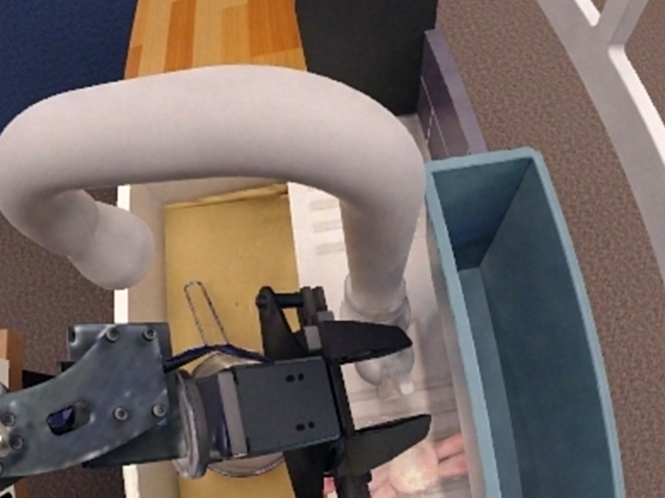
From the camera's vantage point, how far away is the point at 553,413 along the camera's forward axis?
0.575ft

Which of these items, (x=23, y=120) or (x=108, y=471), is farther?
(x=108, y=471)

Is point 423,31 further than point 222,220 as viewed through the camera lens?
No

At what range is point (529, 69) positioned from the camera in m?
1.01

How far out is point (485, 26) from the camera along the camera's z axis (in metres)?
1.07

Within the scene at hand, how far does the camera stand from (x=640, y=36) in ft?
3.39

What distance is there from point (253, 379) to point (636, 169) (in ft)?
0.40

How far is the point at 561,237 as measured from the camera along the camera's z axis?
0.500 ft

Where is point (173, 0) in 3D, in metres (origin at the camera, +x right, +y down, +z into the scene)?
(-0.183, -0.285, 0.457)

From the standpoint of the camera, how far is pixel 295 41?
0.41 meters

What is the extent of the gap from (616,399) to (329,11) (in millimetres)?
855

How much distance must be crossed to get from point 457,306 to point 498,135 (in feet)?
2.99

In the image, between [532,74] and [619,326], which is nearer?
[619,326]

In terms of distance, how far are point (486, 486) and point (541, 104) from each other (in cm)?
104.1

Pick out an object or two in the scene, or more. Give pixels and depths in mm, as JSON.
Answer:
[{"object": "faucet", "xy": [263, 116], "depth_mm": 88}]

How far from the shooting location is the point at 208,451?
0.14m

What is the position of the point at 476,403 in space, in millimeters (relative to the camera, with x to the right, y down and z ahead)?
(46, 49, 138)

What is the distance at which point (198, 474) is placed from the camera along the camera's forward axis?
0.14 meters
